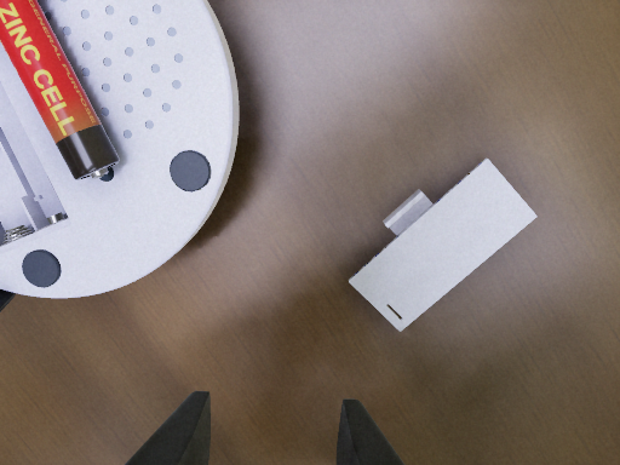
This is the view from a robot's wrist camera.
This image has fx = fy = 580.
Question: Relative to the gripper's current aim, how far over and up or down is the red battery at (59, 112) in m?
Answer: Left by 0.044 meters / up by 0.048 meters

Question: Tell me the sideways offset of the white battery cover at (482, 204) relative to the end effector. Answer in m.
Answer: Right by 0.056 meters

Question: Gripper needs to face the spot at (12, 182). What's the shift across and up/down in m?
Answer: Left by 0.067 meters / up by 0.025 meters

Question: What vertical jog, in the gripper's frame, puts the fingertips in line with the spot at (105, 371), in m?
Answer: Down by 0.046 meters

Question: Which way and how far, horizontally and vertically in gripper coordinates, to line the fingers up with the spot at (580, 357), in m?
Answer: Right by 0.090 meters / down by 0.036 meters

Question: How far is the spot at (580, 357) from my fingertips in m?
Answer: ~0.116 meters

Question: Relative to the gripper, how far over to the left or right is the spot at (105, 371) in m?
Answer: Left by 0.059 meters

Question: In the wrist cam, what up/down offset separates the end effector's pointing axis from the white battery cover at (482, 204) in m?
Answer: Up by 0.011 meters

